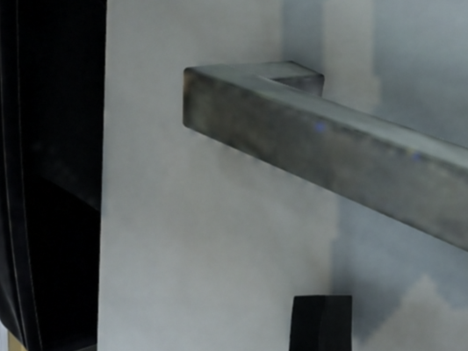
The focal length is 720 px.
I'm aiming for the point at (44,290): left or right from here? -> Left
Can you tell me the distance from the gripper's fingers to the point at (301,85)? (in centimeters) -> 5.7 centimetres
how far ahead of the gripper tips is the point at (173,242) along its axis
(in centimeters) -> 5.0 centimetres
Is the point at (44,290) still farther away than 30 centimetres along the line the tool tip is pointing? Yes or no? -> No
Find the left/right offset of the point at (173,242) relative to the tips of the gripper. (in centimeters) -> Left by 4.6 centimetres
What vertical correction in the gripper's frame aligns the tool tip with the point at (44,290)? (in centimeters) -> Down by 9.1 centimetres
